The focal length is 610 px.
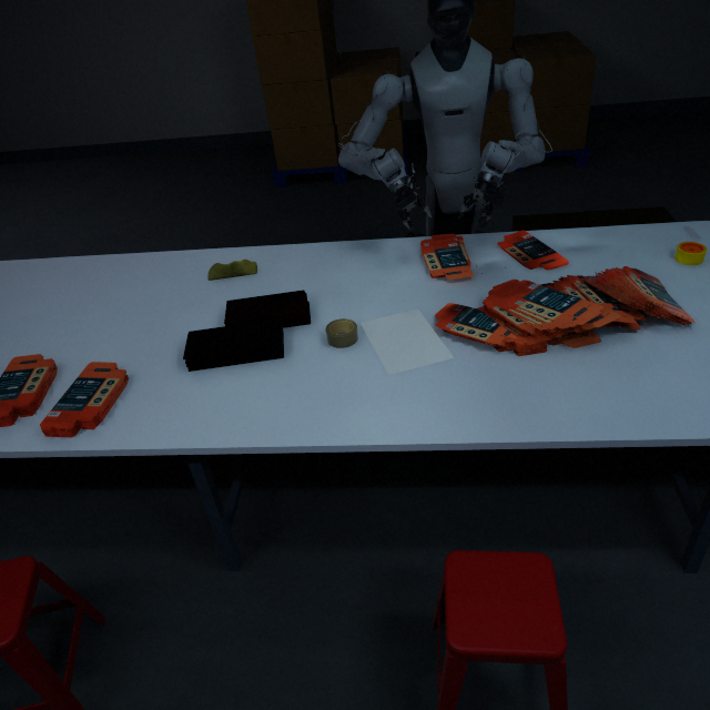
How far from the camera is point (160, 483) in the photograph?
2.536 m

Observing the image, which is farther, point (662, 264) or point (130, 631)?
point (662, 264)

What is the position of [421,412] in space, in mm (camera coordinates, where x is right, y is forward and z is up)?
(184, 1702, -159)

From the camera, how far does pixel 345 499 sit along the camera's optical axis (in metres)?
2.372

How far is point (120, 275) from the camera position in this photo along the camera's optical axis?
2537 millimetres

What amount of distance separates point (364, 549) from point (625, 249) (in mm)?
1481

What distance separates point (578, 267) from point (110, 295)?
179.2 centimetres

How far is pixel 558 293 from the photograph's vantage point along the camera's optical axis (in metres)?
1.948

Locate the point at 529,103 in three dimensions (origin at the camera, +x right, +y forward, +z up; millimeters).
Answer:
(668, 2336, 961)

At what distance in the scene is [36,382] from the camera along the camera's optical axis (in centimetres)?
191.5

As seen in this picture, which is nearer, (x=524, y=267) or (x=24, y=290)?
(x=524, y=267)

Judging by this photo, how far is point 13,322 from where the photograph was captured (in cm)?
231.6

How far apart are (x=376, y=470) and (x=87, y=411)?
1151 mm

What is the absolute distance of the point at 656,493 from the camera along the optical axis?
2.256 meters

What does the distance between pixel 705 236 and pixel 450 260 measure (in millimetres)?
970

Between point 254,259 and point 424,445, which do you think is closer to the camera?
point 424,445

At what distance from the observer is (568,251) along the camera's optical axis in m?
2.338
